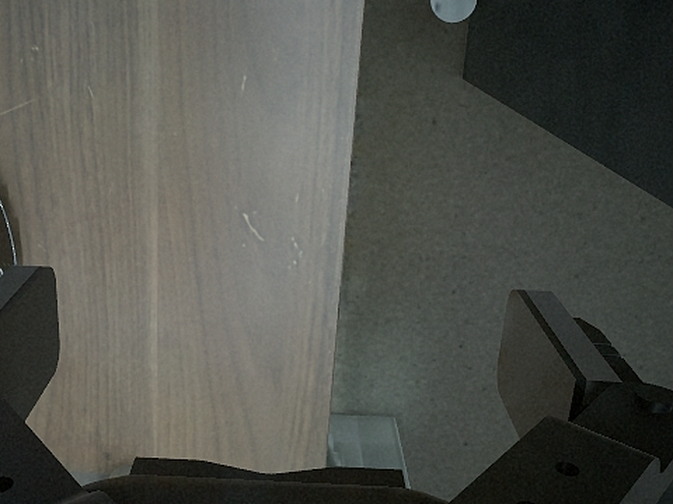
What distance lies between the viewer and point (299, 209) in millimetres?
449

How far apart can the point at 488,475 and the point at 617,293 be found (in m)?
1.434

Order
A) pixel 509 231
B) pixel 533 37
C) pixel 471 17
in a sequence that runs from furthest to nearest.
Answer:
pixel 509 231 > pixel 471 17 > pixel 533 37

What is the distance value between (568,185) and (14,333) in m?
1.318

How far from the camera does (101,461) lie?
500mm

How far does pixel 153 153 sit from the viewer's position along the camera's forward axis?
0.434 meters

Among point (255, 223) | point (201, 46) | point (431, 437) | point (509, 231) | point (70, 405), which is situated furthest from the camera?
point (431, 437)

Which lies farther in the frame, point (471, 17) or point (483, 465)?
point (483, 465)

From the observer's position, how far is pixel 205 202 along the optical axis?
1.460 feet

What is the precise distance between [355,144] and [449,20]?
0.424 meters

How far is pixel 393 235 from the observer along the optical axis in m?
1.373

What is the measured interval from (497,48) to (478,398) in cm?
69.7

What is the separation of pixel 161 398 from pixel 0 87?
0.209 metres

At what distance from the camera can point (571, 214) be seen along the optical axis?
4.505ft

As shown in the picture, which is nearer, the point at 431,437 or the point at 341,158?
the point at 341,158

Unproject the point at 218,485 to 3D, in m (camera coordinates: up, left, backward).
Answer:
(-0.025, 0.013, -0.084)

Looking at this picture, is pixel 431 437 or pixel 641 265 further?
pixel 431 437

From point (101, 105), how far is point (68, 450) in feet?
0.743

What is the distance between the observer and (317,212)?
0.450 metres

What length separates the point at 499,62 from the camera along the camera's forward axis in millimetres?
1050

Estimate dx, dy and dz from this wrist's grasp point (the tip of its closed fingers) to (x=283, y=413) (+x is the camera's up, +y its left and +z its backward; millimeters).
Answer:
(-91, 23, -338)

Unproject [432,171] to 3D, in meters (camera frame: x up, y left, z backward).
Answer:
(0.138, -0.164, -1.338)

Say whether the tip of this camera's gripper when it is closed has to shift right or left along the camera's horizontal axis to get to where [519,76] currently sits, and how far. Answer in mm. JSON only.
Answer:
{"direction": "right", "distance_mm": 232}

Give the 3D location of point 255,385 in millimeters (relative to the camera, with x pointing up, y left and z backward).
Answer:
(-84, 51, -485)

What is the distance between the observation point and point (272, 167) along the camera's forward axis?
17.31 inches

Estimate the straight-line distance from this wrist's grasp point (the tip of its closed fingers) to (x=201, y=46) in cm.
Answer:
29.6

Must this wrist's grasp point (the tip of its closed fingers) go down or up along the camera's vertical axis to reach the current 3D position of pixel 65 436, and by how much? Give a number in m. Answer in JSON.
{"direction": "down", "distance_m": 0.107}
